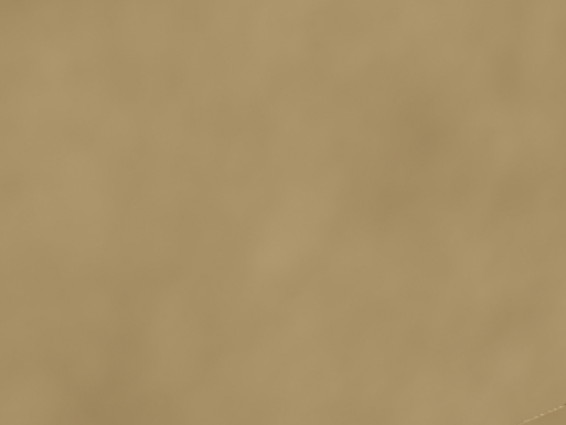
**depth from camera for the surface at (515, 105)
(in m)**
0.821 m

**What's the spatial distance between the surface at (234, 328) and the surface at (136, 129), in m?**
0.099 m

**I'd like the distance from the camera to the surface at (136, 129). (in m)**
0.729 m

